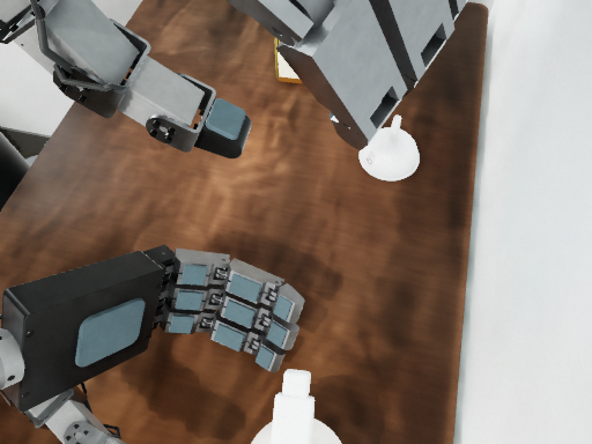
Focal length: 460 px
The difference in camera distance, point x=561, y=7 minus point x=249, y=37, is -0.341 meters.
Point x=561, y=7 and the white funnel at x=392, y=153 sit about 0.238 meters from each other.
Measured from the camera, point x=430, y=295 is 0.539 meters away.
